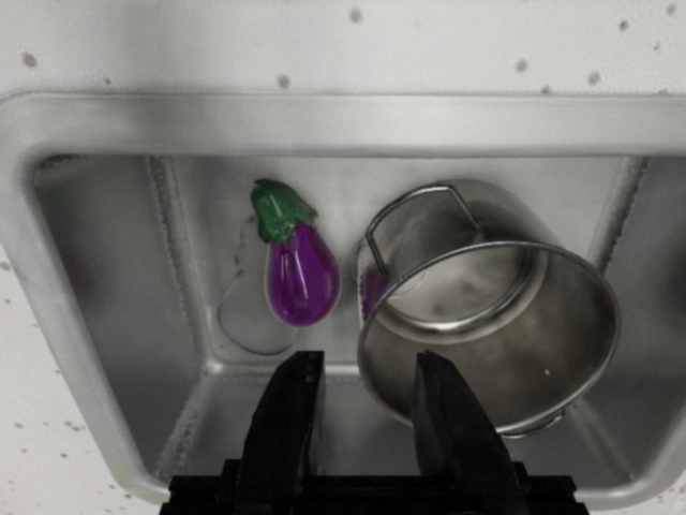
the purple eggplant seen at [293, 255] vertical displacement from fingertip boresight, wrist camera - up by 0.010 meters
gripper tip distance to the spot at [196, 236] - 0.113 meters
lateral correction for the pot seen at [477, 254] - right by 0.058 meters
